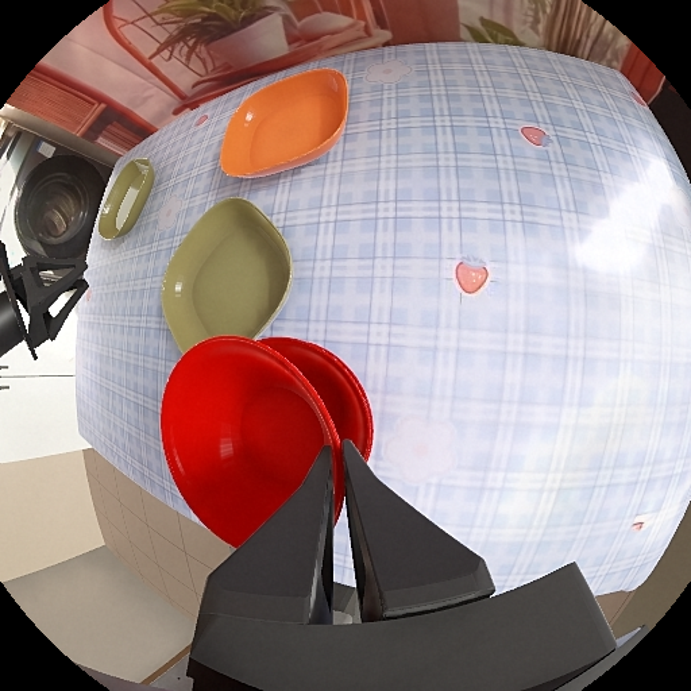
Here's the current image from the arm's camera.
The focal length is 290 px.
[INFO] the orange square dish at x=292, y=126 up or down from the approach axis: Up
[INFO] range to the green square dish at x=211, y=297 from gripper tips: 9 inches
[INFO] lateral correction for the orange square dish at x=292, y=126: Left
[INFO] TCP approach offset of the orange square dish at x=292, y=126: 9 inches
